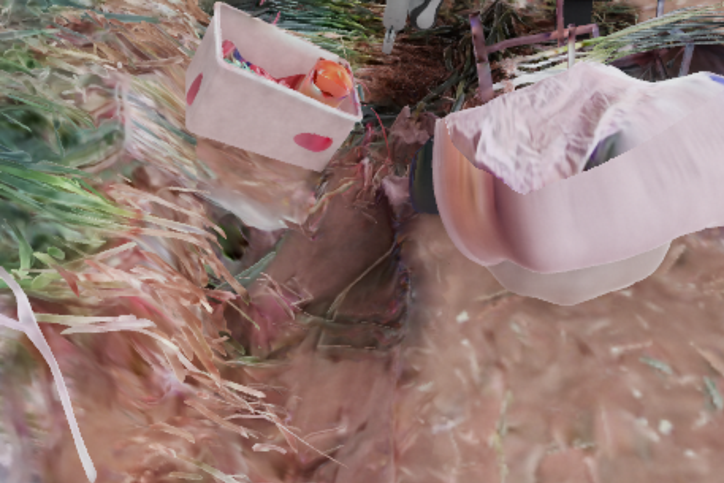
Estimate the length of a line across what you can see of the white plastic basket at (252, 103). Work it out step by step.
Physical size ≈ 58.0 cm
Opposite edges: (191, 61), (351, 128)
Size in the image = √((351 − 191)² + (128 − 61)²) = 173 px
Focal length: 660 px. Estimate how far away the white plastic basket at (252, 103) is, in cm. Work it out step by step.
Distance = focal length × physical size ÷ size in the image = 660 × 58.0 ÷ 173 = 221.3 cm
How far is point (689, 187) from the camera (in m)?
1.59
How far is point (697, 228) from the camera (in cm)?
162.3
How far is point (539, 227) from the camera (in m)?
1.63
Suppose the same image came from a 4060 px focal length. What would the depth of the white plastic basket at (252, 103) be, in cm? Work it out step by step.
Distance = focal length × physical size ÷ size in the image = 4060 × 58.0 ÷ 173 = 1361.2 cm
